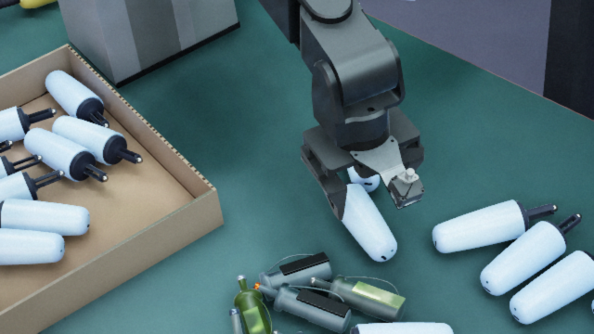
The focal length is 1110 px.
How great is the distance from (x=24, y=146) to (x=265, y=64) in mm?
318

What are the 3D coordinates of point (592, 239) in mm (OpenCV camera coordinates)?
(309, 76, 1162)

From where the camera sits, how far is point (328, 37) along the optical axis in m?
1.029

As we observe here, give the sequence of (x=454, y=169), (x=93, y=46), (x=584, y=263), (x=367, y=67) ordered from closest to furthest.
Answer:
(x=367, y=67) < (x=584, y=263) < (x=454, y=169) < (x=93, y=46)

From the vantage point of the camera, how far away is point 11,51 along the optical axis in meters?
1.493

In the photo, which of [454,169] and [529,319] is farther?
[454,169]

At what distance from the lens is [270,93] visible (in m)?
1.381

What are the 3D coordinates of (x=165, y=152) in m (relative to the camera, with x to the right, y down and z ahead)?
(-0.149, -0.016, 1.263)

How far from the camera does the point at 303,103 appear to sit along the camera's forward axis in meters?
1.361

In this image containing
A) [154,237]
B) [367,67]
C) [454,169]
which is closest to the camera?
[367,67]

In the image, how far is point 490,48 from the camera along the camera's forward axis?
9.167 ft

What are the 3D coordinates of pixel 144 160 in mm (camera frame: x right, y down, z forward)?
(-179, -7, 1307)

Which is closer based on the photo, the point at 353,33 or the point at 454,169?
the point at 353,33

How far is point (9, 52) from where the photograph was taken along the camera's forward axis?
1492 mm

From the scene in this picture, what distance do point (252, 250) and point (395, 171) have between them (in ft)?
0.714

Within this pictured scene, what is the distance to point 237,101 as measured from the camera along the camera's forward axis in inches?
54.15

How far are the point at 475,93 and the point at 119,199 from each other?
0.445m

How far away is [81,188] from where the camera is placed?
1.282 m

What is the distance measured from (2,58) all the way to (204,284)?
51.0cm

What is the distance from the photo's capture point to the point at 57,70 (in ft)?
4.576

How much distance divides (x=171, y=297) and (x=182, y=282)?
0.072 feet

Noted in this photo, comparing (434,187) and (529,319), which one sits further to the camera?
(434,187)

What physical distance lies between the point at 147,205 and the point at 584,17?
0.659m
